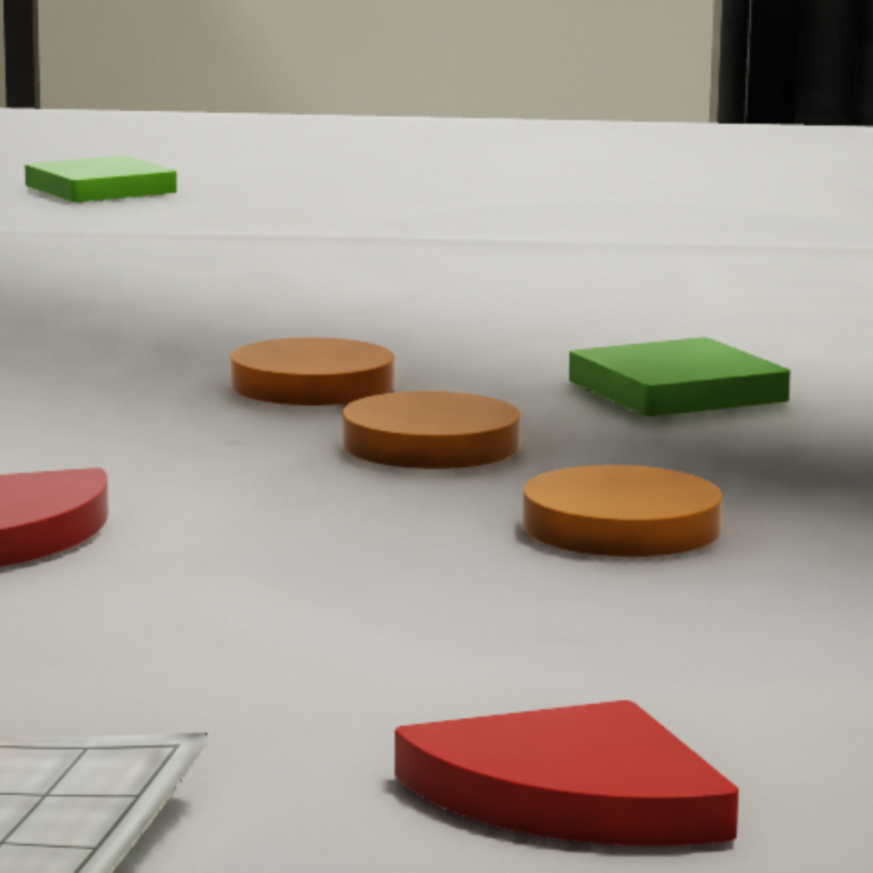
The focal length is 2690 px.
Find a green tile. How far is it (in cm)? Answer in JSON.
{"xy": [679, 386], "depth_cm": 40.3}
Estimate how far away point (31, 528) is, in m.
0.33
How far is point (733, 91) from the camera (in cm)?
89.2
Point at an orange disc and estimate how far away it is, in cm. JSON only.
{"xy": [410, 442], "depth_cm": 37.2}
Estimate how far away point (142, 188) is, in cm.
58.5
